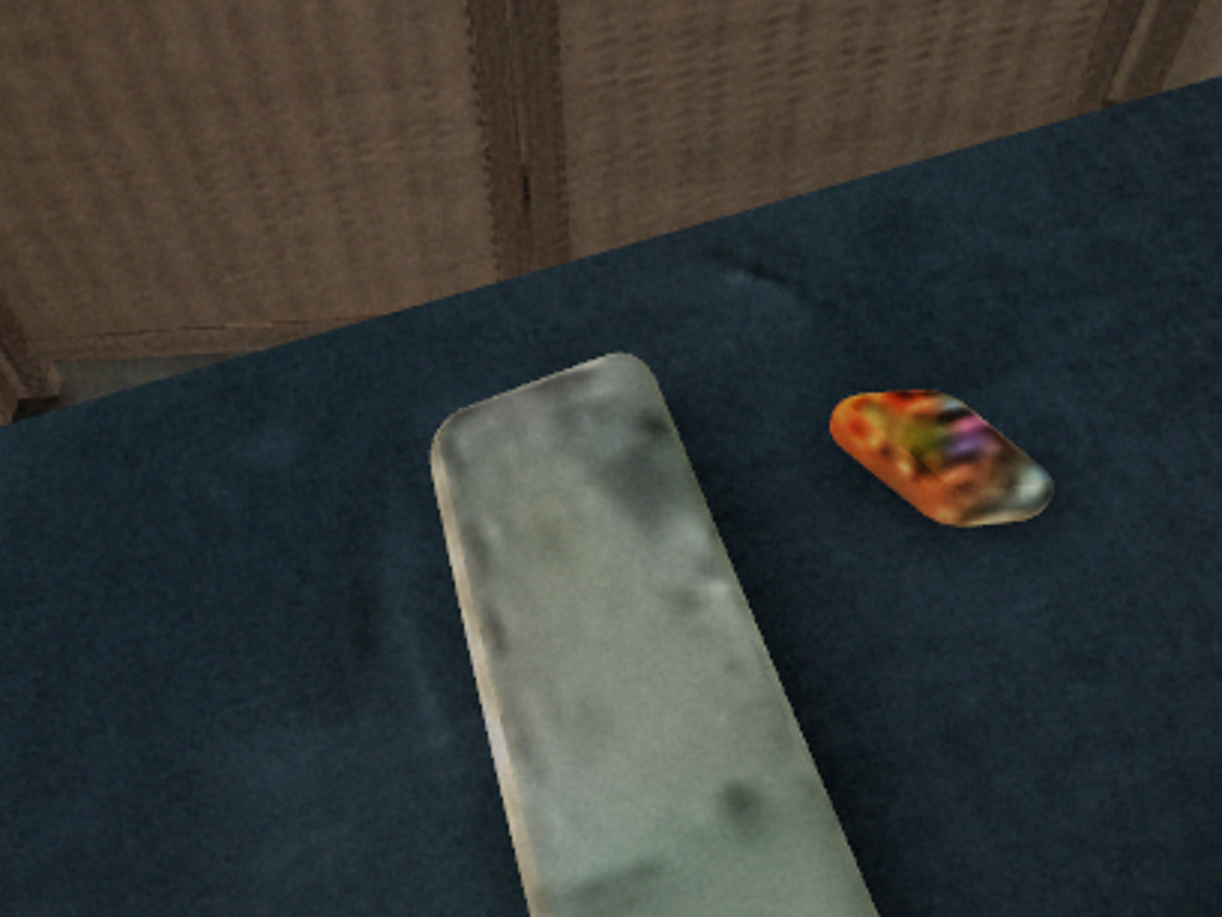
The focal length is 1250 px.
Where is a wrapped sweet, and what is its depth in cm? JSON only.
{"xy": [903, 454], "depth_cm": 19.9}
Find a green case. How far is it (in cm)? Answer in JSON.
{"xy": [624, 723], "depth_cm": 15.8}
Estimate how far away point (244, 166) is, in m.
1.007
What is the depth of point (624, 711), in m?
0.159
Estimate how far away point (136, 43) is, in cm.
90.6
